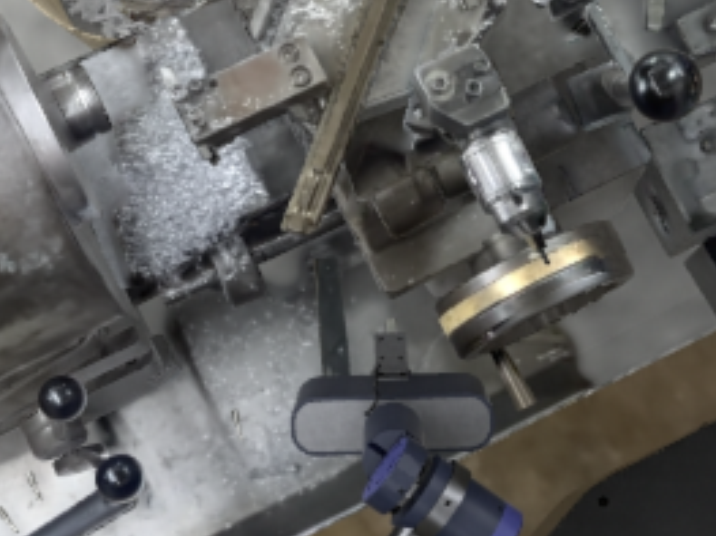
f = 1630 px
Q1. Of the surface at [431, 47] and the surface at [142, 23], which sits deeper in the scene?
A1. surface at [142, 23]

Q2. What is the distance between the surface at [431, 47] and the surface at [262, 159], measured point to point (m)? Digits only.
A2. 0.21

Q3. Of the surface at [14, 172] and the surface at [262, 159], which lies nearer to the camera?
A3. surface at [14, 172]

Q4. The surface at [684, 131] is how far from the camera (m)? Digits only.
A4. 1.32

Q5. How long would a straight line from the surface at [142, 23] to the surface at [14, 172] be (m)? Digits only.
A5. 0.48

